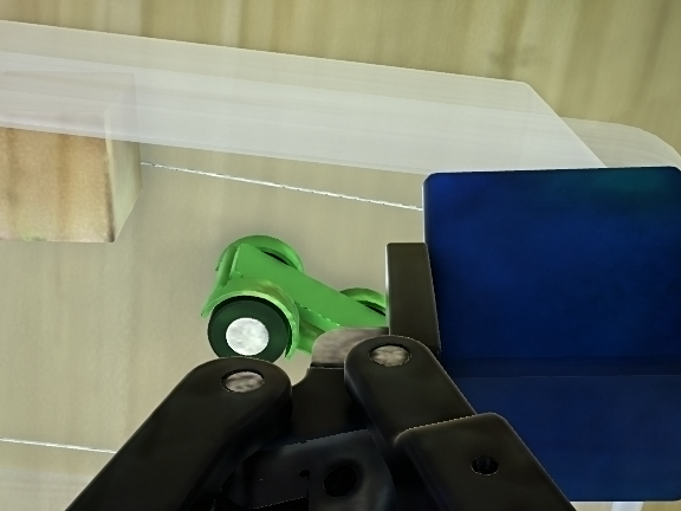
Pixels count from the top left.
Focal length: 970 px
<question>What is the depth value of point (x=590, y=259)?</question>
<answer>~167 millimetres</answer>
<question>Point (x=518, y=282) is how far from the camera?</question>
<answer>~165 millimetres</answer>
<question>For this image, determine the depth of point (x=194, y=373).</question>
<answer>~122 millimetres</answer>
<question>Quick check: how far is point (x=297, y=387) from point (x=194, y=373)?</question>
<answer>~15 millimetres</answer>
